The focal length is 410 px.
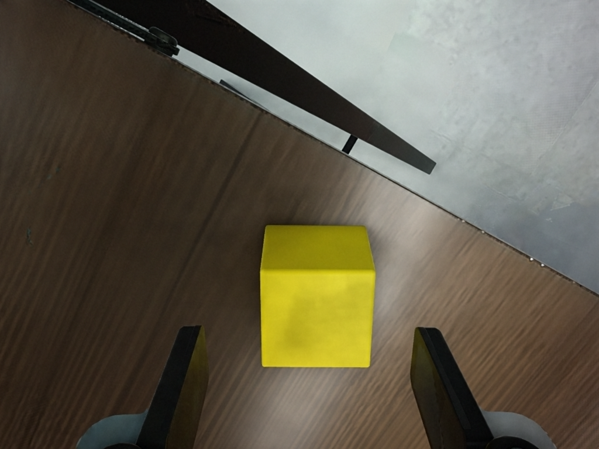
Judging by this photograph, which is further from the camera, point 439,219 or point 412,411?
point 412,411

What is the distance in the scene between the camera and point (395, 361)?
0.185 metres

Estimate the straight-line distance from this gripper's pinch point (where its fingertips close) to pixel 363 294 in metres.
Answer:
0.031

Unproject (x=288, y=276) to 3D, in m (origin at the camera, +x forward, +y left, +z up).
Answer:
(0.144, 0.004, -0.018)

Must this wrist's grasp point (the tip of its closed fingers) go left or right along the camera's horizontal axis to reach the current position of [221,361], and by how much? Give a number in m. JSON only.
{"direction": "left", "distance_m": 0.038}

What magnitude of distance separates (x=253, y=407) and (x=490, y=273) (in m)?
0.122

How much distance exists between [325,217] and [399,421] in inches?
4.15

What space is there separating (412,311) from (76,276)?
0.472 ft

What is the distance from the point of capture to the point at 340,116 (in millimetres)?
416

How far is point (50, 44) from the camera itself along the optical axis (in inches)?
5.87

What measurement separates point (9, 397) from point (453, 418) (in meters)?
0.199

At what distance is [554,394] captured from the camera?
0.190 meters

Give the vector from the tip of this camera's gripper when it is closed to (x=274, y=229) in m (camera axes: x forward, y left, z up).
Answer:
(0.040, 0.013, 0.033)

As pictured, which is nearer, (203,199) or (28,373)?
(203,199)

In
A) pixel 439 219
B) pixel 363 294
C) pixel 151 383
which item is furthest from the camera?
pixel 151 383

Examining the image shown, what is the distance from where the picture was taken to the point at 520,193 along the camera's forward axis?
88.2 centimetres

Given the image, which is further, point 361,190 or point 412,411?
point 412,411

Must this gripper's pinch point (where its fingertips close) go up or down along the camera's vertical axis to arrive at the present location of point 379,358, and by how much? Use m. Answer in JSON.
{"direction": "down", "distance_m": 0.025}

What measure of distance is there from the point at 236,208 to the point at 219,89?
0.150ft

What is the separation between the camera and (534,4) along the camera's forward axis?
2.564 feet

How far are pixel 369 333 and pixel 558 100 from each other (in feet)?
2.915

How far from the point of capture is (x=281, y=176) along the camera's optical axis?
6.39 inches

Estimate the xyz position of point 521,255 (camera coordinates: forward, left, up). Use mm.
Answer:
(171, -92, -13)

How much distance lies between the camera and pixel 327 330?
0.150 m

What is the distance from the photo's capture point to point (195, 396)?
107 mm

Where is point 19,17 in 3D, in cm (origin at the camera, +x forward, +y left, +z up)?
(14.7, 10.0, 7.4)

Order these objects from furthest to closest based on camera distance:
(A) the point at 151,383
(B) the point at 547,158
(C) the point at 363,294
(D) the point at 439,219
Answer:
(B) the point at 547,158 → (A) the point at 151,383 → (D) the point at 439,219 → (C) the point at 363,294
